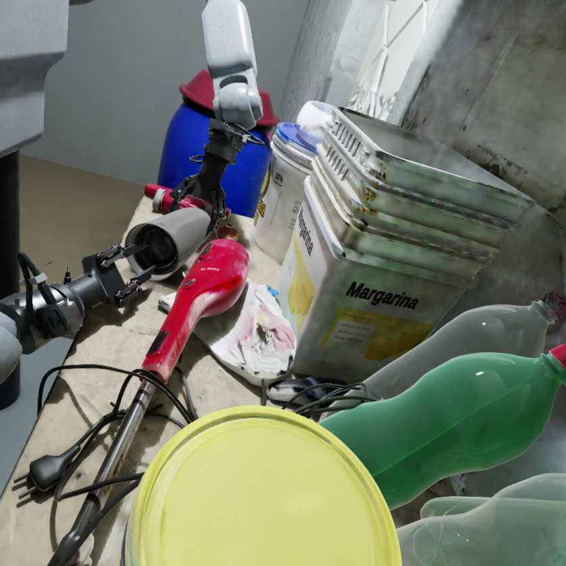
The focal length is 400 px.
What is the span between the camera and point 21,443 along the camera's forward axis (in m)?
1.055

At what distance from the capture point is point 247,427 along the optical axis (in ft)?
1.058

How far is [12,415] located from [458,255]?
1203 mm

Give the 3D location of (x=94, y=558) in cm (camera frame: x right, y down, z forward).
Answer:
(-17.7, 25.8, 38.0)

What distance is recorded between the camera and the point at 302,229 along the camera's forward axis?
27.73 inches

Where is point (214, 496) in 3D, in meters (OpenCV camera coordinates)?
(-0.046, 0.142, 0.270)

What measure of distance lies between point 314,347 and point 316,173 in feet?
0.938

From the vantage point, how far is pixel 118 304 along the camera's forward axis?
0.619 metres

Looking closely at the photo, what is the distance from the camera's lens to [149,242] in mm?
749

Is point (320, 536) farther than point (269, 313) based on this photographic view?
No

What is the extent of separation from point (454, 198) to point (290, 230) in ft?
1.517

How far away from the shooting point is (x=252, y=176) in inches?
82.63

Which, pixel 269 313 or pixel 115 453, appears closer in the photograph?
pixel 115 453

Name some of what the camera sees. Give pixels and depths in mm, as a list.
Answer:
- green plastic bottle (402,439): 375 mm
- rectangular tub (354,197): 514 mm

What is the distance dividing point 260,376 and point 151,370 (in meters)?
0.177

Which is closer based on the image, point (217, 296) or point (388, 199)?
point (388, 199)

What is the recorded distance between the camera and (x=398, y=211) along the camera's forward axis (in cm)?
50.1

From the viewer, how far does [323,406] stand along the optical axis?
594 millimetres
